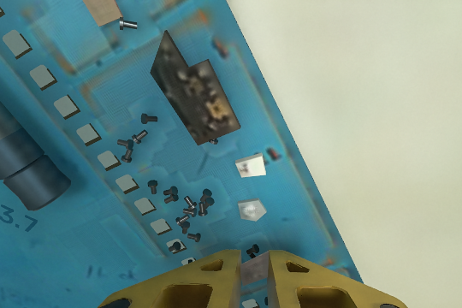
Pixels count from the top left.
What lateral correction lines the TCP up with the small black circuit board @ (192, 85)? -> Approximately 1.5 cm left.
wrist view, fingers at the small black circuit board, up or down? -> Nudge it up.
